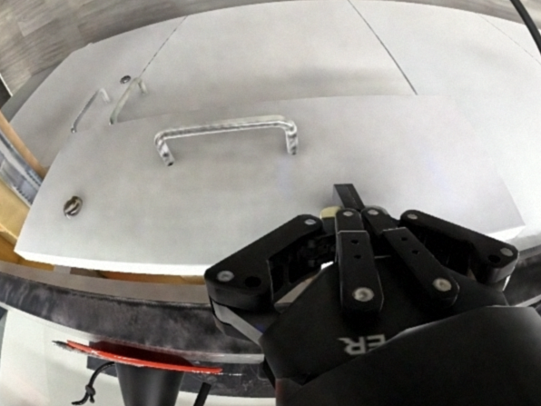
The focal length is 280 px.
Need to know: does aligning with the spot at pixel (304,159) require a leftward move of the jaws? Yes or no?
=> yes
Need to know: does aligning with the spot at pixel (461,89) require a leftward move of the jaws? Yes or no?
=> no
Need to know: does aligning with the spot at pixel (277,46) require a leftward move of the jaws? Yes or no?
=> yes
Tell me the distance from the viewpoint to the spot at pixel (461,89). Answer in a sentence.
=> Its depth is about 353 mm.
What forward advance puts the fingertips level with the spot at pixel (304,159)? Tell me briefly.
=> 41 mm ahead.
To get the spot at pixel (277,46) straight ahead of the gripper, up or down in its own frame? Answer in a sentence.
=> Shift up.
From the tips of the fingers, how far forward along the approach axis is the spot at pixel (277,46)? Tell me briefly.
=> Roughly 343 mm.
